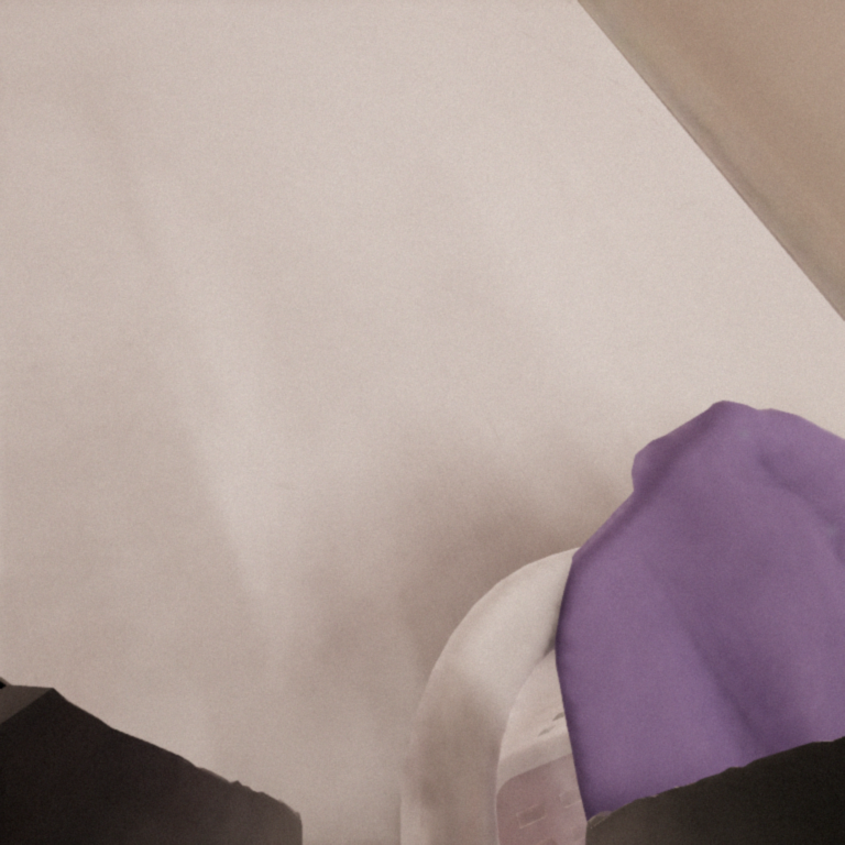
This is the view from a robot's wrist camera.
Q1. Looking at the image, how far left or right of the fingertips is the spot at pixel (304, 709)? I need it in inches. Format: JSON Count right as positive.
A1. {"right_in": -1.5}

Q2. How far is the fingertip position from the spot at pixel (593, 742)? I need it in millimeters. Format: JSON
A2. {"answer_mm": 25}

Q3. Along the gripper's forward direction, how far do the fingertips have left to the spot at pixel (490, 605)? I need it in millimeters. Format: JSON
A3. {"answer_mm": 21}

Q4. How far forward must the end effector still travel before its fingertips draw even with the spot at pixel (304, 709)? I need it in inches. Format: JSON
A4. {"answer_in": 3.6}

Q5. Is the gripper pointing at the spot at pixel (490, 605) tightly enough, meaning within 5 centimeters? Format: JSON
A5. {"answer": true}

